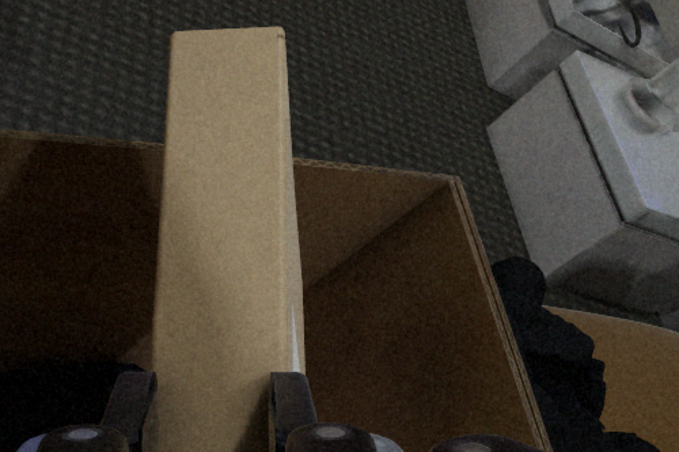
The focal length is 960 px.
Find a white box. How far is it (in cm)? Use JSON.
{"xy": [624, 187], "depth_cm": 166.9}
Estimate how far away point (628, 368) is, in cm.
90.5
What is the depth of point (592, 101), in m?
1.782
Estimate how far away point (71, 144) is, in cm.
31.6
